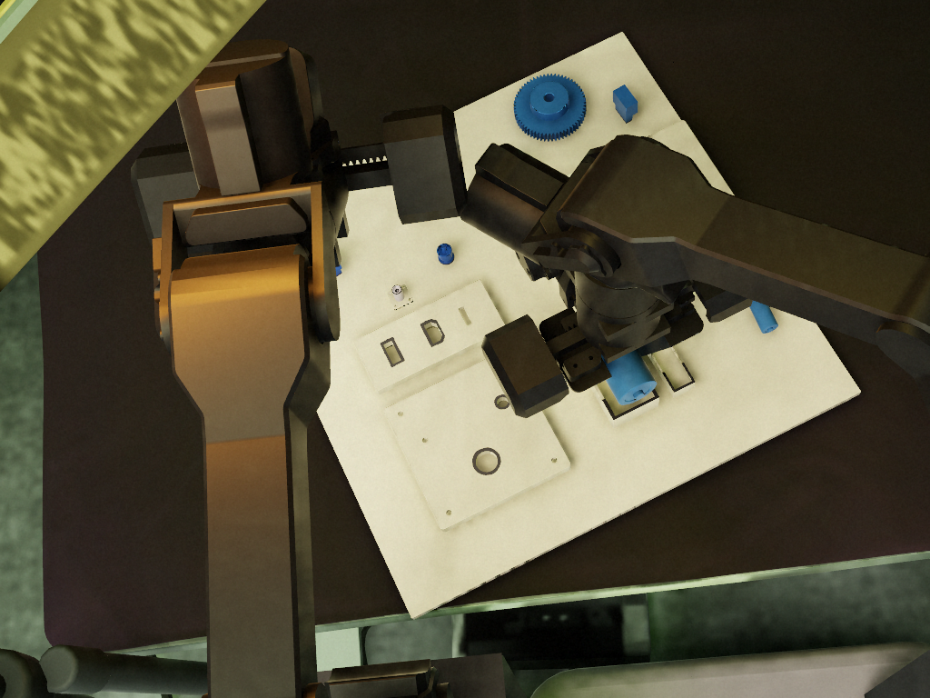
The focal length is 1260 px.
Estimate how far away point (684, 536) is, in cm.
94.8
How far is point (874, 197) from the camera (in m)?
1.035
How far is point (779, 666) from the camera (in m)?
1.429
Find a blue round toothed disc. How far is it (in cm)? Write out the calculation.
Pixel: (546, 113)
Opposite edges: (514, 112), (585, 103)
Size in the image = sqrt((585 - 514)^2 + (112 - 103)^2) = 72 px
True size ≈ 6.2 cm
Distance = focal length * true size / size in the image = 1260 * 6.2 / 72 = 108.5 cm
